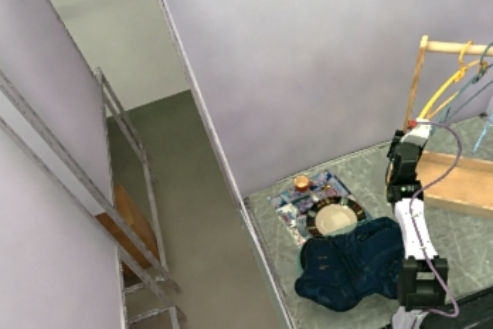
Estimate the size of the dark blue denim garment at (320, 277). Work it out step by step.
True size ≈ 22.9 cm
Opposite edges: (306, 249), (337, 311)
Apparent size = √((337 − 306)² + (311 − 249)²) = 69 px
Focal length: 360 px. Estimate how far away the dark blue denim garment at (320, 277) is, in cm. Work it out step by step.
Distance from the camera = focal length × true size ÷ apparent size = 360 × 22.9 ÷ 69 = 119.5 cm
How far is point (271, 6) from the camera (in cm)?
101.7
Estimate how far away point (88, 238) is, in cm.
130.2
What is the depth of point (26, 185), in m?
1.028
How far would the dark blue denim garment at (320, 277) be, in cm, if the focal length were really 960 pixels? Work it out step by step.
Distance from the camera = focal length × true size ÷ apparent size = 960 × 22.9 ÷ 69 = 318.6 cm
